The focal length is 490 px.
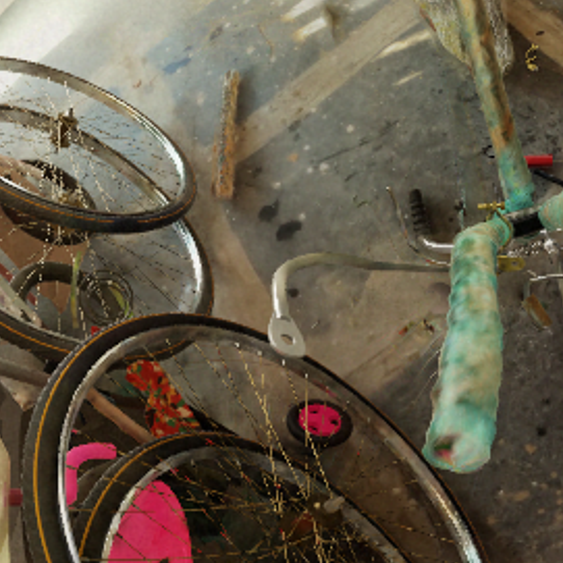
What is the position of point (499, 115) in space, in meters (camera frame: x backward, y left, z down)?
(-0.543, -0.276, -0.205)

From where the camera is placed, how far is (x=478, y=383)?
21.2cm

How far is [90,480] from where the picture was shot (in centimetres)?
66.6

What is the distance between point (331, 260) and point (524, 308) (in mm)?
259

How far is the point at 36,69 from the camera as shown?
123.4 cm

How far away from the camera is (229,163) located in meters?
1.24

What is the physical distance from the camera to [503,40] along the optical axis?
0.90m

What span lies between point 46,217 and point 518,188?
788 mm

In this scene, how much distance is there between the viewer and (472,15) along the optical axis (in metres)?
0.49

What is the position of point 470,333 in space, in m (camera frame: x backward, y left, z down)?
(-0.236, -0.094, 0.030)

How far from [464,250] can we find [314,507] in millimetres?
452

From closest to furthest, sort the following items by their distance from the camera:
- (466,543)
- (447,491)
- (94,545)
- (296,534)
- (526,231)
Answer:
(94,545), (526,231), (296,534), (466,543), (447,491)

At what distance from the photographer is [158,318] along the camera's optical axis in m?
0.73

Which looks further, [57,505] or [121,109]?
[121,109]

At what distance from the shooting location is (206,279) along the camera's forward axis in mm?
1136

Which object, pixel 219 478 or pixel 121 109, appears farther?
pixel 121 109

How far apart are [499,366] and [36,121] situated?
1.24 meters
